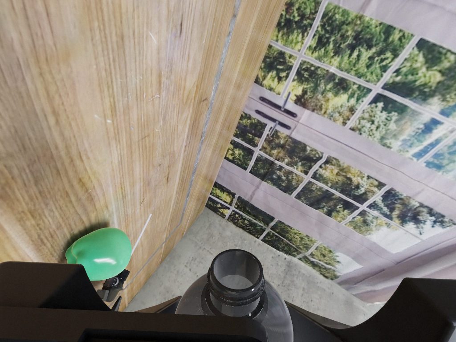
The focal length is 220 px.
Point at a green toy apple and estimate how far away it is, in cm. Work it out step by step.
Location: (116, 246)
Opposite edges: (89, 233), (111, 277)
Apparent size = sqrt((111 - 89)**2 + (277 - 233)**2) = 49 px
Actual size ~ 6.6 cm
Depth = focal length * actual size / apparent size = 220 * 6.6 / 49 = 29.6 cm
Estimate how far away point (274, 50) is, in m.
0.596
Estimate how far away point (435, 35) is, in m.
0.437
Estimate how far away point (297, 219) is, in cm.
91.3
